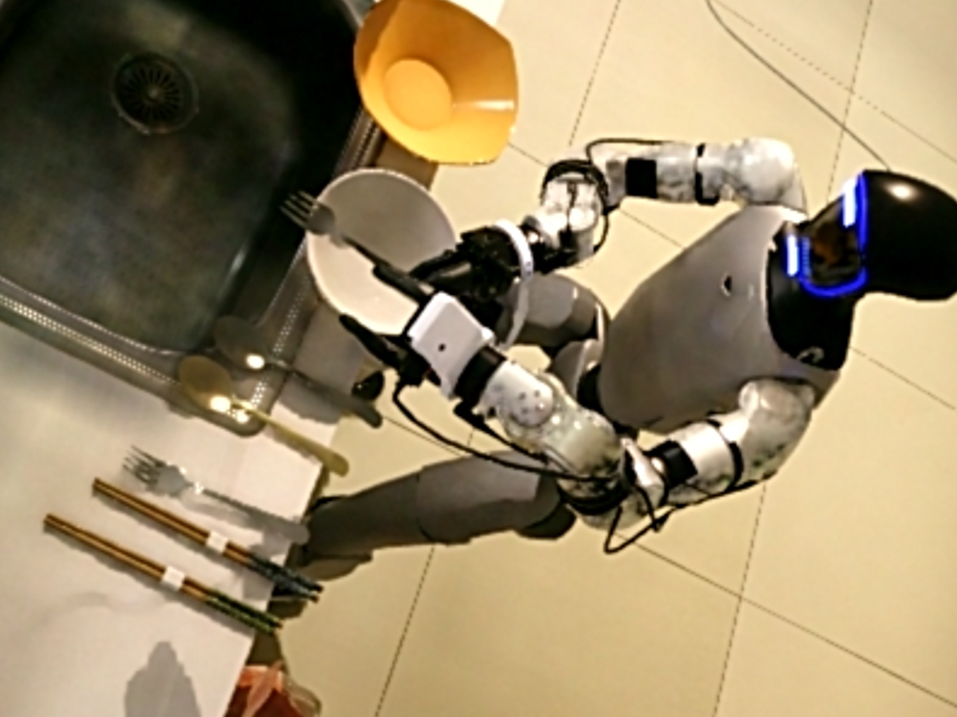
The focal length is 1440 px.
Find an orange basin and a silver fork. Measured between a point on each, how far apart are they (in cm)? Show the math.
Orange basin: at (432, 47), depth ≈ 157.9 cm
Silver fork: at (321, 216), depth ≈ 120.9 cm
Gap in the image plane ≈ 20.4 cm
Depth gap = 157.9 - 120.9 = 37.0 cm
Total distance = sqrt(gap in the image plane^2 + depth gap^2) = sqrt(20.4^2 + 37.0^2) = 42.3 cm
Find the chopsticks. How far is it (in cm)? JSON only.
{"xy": [122, 553], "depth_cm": 125.3}
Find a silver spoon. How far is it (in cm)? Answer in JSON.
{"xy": [241, 350], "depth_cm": 137.1}
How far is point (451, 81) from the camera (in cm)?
159.0
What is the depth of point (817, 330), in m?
1.395
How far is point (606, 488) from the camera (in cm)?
115.4
